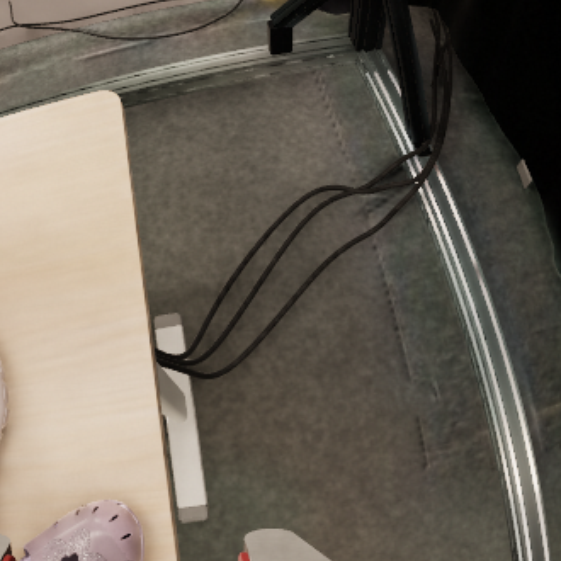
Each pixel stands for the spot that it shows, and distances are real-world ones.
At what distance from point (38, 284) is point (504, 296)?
3.191 ft

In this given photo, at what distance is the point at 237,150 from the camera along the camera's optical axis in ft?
3.941

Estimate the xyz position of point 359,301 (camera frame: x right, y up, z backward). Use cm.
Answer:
(16.1, -4.2, -108.3)

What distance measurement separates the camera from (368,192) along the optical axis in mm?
1143

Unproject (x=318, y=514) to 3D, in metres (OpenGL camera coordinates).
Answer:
(0.087, -0.428, -0.934)

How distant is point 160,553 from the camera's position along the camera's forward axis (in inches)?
13.44

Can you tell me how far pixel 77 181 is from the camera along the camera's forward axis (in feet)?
1.461

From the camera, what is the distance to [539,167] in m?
1.138

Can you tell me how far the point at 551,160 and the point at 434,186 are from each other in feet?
0.952

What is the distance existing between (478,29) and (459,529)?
1.094 metres

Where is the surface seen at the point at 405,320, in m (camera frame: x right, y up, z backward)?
(0.256, -0.079, -1.072)

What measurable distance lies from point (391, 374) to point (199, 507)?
44.2cm

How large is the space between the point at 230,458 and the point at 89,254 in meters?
0.653

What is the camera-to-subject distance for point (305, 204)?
1156mm

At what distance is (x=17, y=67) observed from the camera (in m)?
1.300

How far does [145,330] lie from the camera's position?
1.311 feet

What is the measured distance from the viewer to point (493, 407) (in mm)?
966
